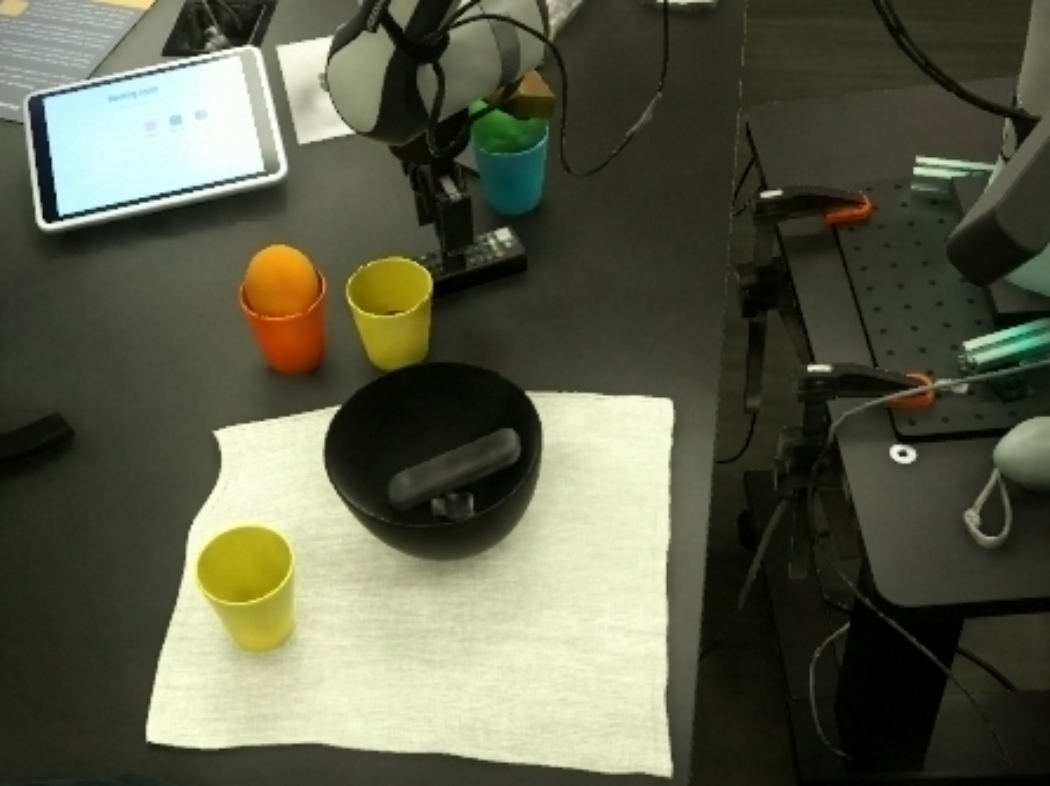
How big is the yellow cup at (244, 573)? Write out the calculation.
Physical size ~ 10.0 cm
Endpoints: (243, 525), (248, 651)
Size in the image = sqrt((248 - 243)**2 + (651 - 525)**2) = 126 px
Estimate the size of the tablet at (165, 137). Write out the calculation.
Physical size ~ 26.1 cm
Endpoints: (31, 167), (274, 114)
Size in the image = sqrt((274 - 31)**2 + (167 - 114)**2) = 249 px
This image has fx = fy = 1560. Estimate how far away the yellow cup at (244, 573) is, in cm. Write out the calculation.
Distance from the camera = focal length * physical size / size in the image = 1560 * 10.0 / 126 = 123.8 cm
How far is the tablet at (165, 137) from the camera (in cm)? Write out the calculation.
Distance from the camera = focal length * physical size / size in the image = 1560 * 26.1 / 249 = 163.5 cm
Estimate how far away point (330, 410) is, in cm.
139.9
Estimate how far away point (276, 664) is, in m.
1.23
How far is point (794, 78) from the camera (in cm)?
285.9
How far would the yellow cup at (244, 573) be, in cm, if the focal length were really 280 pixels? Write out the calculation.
Distance from the camera = focal length * physical size / size in the image = 280 * 10.0 / 126 = 22.2 cm
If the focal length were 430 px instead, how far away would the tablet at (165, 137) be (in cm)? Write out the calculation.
Distance from the camera = focal length * physical size / size in the image = 430 * 26.1 / 249 = 45.1 cm
